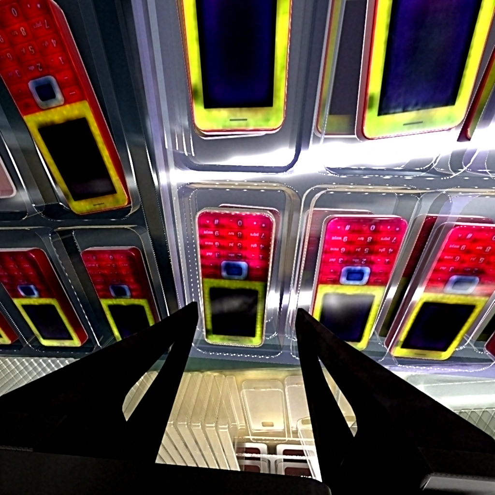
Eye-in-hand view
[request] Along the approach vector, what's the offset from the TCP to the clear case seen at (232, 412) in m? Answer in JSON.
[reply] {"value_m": 0.059}
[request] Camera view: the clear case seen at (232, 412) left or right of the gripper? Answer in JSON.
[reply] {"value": "left"}
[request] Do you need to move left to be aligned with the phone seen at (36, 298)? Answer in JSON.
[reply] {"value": true}
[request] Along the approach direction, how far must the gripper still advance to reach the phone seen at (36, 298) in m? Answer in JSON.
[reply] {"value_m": 0.053}
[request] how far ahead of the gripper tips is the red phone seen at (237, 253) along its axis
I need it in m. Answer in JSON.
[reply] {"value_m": 0.030}
